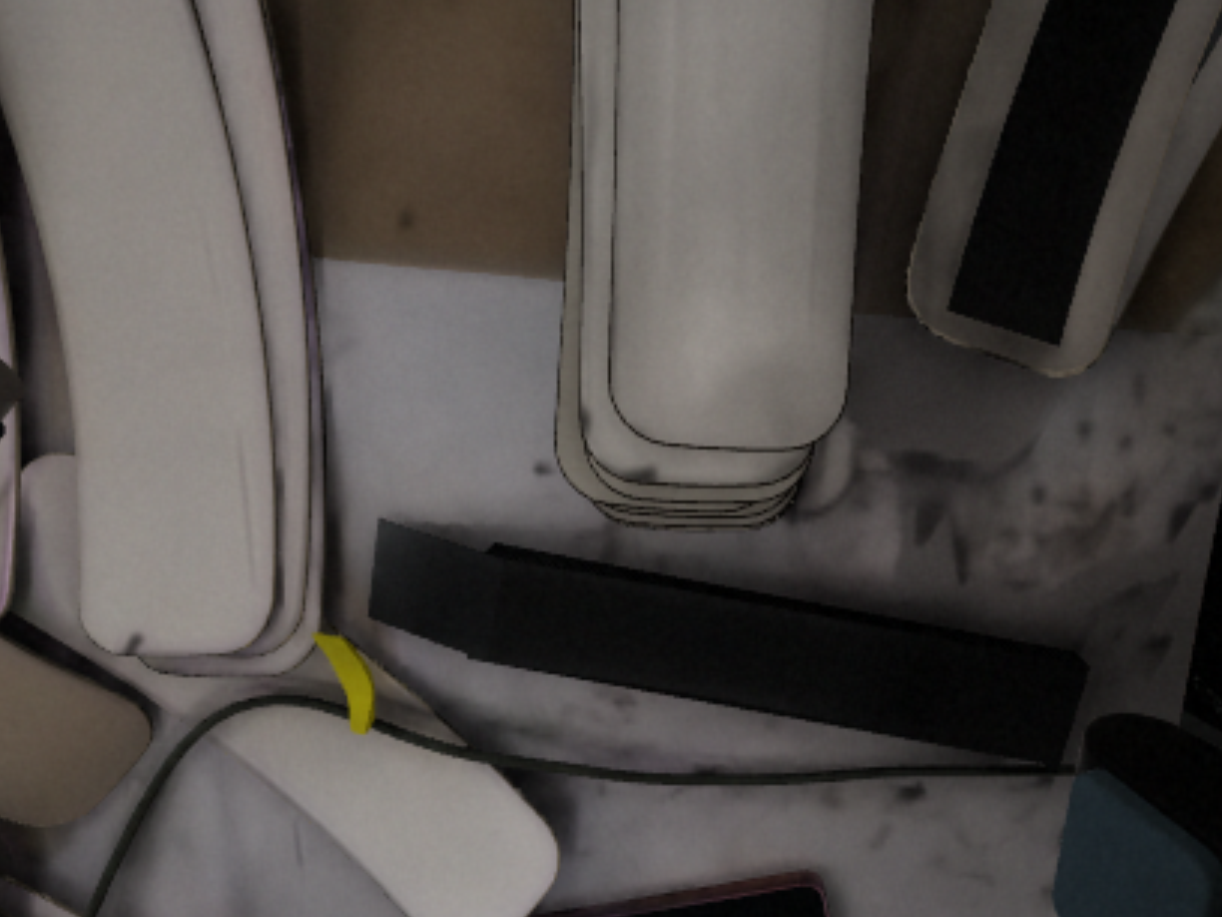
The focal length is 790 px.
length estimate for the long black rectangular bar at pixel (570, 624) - 9 in
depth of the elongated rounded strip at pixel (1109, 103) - 10 in
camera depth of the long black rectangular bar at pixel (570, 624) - 11 in
